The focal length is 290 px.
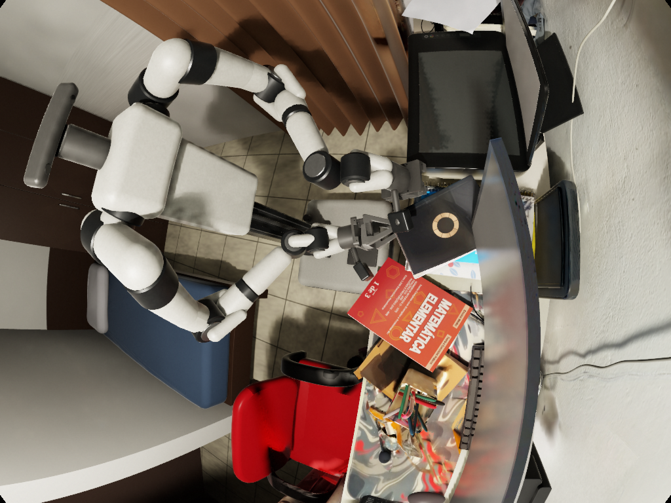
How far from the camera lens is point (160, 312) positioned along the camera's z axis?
426mm

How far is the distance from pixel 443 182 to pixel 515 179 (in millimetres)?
522

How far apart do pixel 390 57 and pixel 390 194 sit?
0.63 meters

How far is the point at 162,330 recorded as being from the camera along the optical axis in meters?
1.49

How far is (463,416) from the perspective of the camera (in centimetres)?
59.5

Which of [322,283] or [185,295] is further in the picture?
[322,283]

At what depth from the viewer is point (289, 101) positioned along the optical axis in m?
0.55

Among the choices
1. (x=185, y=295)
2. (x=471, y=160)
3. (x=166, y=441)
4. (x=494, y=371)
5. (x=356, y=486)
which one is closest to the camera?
(x=494, y=371)

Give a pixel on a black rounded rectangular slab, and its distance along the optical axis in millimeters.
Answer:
(551,215), 462 millimeters

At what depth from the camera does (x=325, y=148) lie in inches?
20.70

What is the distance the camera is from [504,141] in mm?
499

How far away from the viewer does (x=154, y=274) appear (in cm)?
36.9

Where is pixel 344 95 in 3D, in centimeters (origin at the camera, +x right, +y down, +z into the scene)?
(4.6, -81.0, 133.0)

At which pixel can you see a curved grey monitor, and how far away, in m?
(503, 433), 0.236 m

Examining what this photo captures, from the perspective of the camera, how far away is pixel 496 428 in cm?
28.2

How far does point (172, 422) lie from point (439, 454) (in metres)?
1.30

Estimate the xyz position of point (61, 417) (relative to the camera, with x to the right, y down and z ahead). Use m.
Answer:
(-1.330, 0.806, 0.749)

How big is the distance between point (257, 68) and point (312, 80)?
85.7 cm

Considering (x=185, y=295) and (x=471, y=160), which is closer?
(x=185, y=295)

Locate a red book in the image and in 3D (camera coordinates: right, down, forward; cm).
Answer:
[405,316], at (16.3, 15.2, 64.2)
